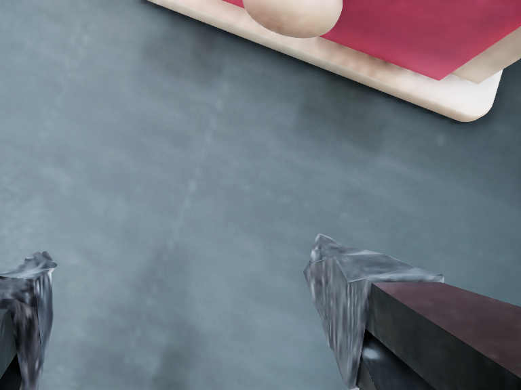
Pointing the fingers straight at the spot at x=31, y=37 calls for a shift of 1.6in left and 0.7in up.
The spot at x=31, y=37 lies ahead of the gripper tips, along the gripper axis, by 3.7in.
